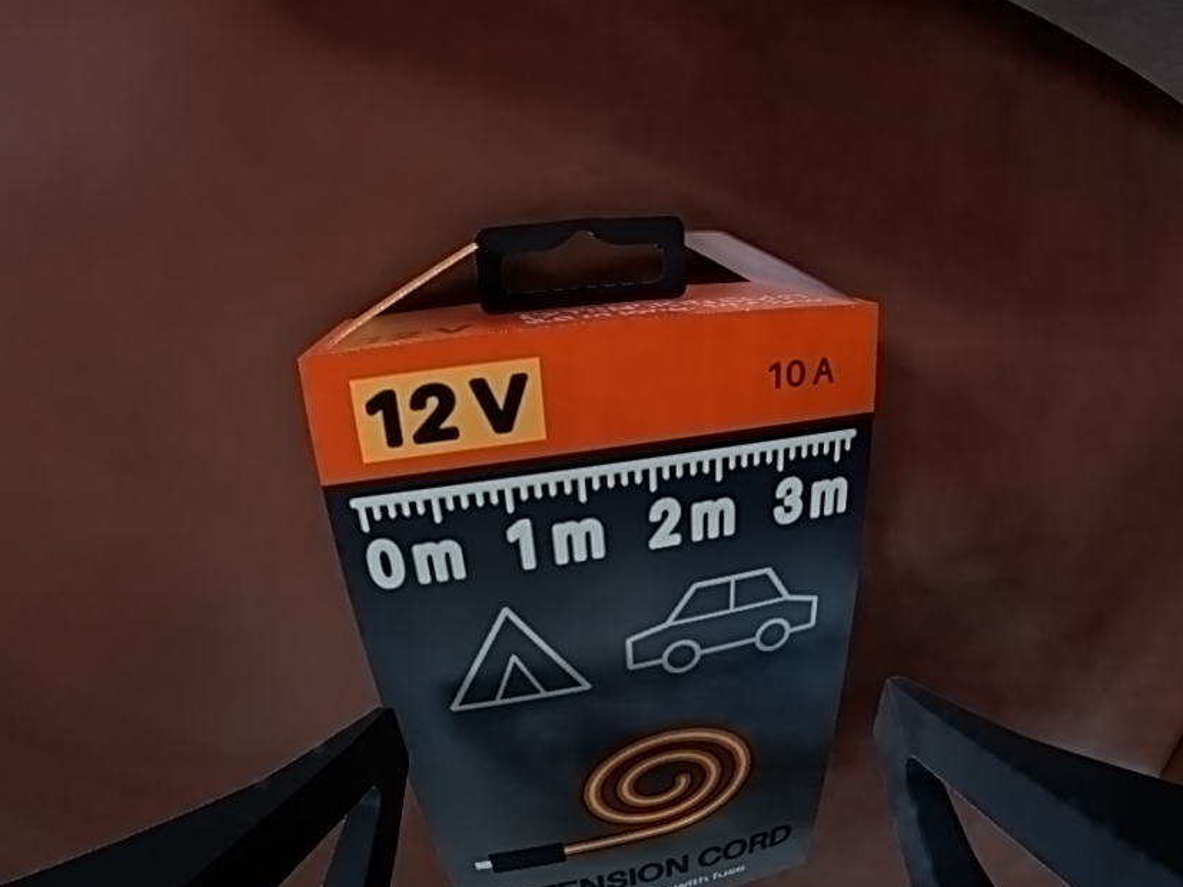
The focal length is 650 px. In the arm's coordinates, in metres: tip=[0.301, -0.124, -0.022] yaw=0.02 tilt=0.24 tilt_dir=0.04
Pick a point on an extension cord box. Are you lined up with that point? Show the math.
Extension cord box: pixel (580, 562)
Spot straight below the gripper: (607, 656)
Gap right in the image ≈ -0.005 m
Gap up in the image ≈ 0.022 m
Image right, in the arm's axes = (cos(yaw), sin(yaw)) = (cos(0.02), sin(0.02)) = (1.000, 0.020)
Image up, in the arm's axes = (-sin(yaw), cos(yaw)) = (-0.020, 1.000)
Move = gap right × image right + gap up × image up = -0.005 × (1.000, 0.020) + 0.022 × (-0.020, 1.000) = (-0.005, 0.022) m
Goal = tip + move = (0.301, -0.124) + (-0.005, 0.022) = (0.296, -0.102) m
Distance to move = √((-0.005)² + 0.022²) = 0.023 m
Lined up (within 0.02 m)? 0.023 ≥ 0.02, so no
